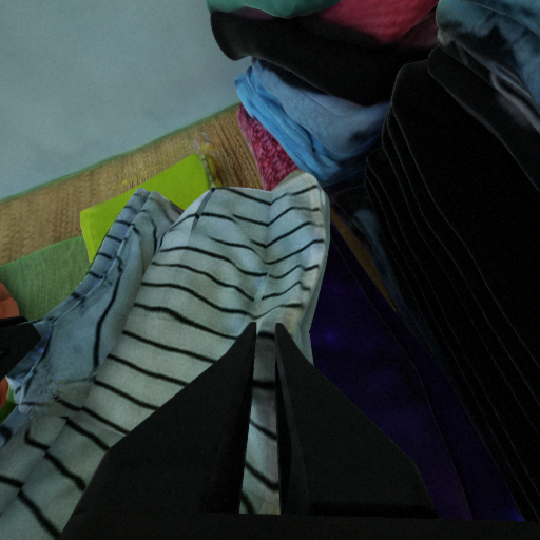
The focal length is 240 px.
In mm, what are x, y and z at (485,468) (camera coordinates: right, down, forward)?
(152, 140, 171)

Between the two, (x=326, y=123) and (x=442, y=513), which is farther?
(x=326, y=123)

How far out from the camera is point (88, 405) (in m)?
0.18

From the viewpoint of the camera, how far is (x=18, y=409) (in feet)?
0.53

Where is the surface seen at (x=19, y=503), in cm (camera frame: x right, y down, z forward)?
(-15.0, 14.0, 14.5)

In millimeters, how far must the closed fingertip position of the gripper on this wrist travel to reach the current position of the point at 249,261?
105

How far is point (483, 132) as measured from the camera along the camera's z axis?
18.8 centimetres

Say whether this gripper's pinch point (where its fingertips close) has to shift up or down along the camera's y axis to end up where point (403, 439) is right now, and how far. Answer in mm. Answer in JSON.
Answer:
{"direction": "down", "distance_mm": 99}

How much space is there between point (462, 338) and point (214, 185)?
0.45 m

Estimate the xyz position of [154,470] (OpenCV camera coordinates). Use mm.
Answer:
(-18, 32, 38)

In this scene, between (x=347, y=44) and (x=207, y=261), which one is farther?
(x=347, y=44)

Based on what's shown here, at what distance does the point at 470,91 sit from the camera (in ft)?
0.54

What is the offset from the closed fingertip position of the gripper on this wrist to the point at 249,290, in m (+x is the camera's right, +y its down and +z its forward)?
(-0.015, -0.013, 0.087)

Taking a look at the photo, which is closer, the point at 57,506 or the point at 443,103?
the point at 57,506

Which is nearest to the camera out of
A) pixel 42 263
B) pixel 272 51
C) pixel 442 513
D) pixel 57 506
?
pixel 57 506

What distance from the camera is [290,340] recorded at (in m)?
0.09

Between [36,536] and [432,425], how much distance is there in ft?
0.83

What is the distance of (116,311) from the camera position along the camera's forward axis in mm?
189

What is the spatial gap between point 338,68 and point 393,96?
3.92 inches

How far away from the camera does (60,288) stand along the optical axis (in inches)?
18.12

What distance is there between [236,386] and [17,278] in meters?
0.67

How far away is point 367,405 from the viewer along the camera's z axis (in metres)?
0.20

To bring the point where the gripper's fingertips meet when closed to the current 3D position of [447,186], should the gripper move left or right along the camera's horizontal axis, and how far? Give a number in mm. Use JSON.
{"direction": "right", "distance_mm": 126}

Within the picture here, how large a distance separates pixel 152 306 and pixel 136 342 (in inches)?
1.15

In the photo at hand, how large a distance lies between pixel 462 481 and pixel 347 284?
0.16 m

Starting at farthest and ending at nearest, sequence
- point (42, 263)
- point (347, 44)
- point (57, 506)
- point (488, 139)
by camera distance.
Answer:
point (42, 263)
point (347, 44)
point (488, 139)
point (57, 506)

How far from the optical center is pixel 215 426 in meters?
0.05
